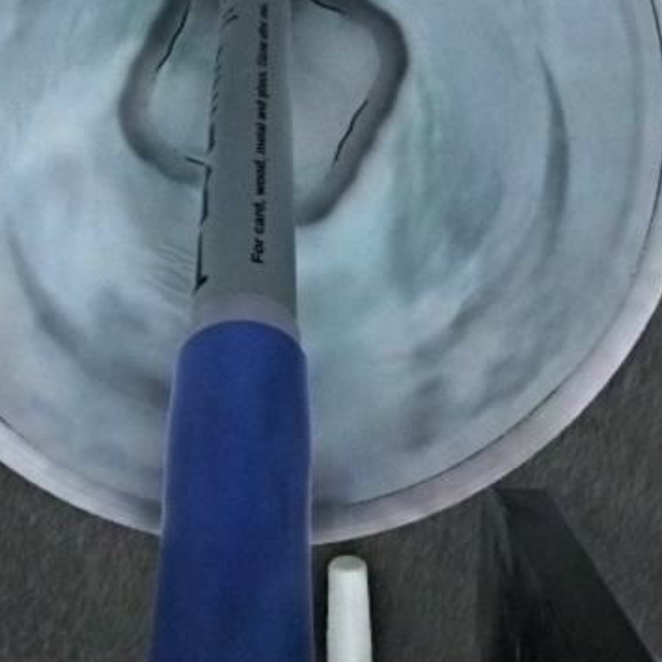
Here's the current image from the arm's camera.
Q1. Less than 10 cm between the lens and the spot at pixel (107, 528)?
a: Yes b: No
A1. b

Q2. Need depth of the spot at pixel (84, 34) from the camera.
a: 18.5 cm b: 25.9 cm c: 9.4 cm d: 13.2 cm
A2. a

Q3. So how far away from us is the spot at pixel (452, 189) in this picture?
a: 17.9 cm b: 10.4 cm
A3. a

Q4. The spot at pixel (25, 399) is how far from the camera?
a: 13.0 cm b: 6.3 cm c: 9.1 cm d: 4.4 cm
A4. a

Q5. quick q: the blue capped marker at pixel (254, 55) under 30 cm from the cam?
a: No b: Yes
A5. b

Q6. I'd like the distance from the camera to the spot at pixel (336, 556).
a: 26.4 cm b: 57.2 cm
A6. a

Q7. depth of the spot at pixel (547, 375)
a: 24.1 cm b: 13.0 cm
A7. b

